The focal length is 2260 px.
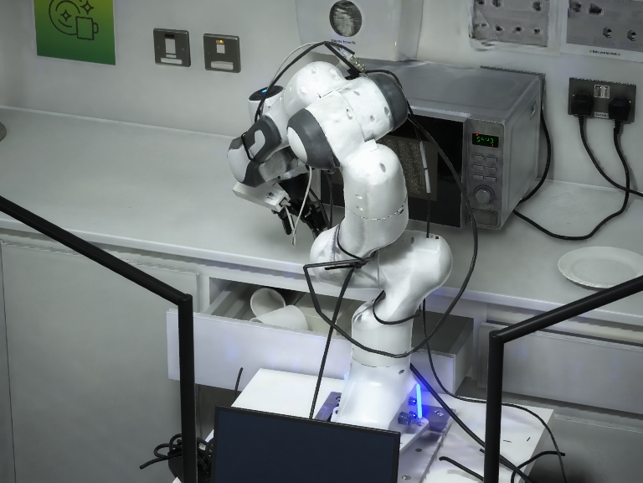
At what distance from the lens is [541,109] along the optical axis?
4864 mm

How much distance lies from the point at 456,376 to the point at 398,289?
481mm

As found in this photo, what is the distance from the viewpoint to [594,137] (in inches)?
191.60

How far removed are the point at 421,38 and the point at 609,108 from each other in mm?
438

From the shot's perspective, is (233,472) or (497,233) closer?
(233,472)

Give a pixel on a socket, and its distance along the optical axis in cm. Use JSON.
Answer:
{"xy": [624, 88], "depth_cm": 479.5}

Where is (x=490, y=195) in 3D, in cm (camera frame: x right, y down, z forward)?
(34.7, -9.4, 464.5)

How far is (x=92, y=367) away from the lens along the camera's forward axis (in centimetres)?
484.5

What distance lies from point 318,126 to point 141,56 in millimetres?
1398

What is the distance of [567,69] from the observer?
4.82 metres

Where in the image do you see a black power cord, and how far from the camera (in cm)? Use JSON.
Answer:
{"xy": [543, 179], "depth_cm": 488.1}

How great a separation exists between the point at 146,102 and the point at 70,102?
0.634 ft

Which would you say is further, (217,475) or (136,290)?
(136,290)

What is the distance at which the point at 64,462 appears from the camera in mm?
4972

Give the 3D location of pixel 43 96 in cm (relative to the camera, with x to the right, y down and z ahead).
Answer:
(-65.1, -33.8, 528.9)

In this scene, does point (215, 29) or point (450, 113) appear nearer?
point (450, 113)

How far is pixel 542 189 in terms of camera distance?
490.2cm

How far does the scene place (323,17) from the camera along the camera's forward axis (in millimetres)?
4818

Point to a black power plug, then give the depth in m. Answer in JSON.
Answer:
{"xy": [580, 106], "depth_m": 4.816}

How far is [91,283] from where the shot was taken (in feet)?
15.61
